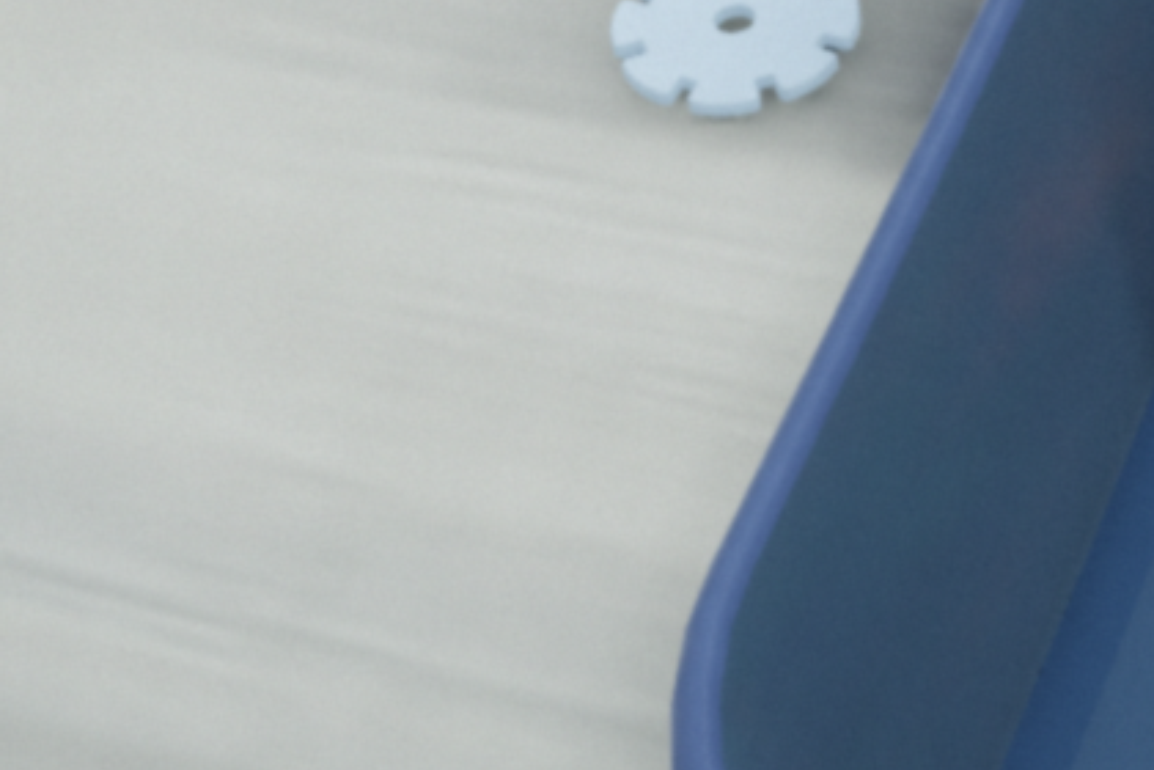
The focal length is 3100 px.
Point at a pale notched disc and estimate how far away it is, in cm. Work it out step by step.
Location: (798, 64)
Endpoints: (609, 34), (860, 34)
Size in pixels = 860 − 609 = 251 px
True size ≈ 3.3 cm
Distance = focal length × true size ÷ size in pixels = 3100 × 3.3 ÷ 251 = 40.8 cm
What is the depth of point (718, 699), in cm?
26.0
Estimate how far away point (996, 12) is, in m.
0.304
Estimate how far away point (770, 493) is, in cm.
27.1
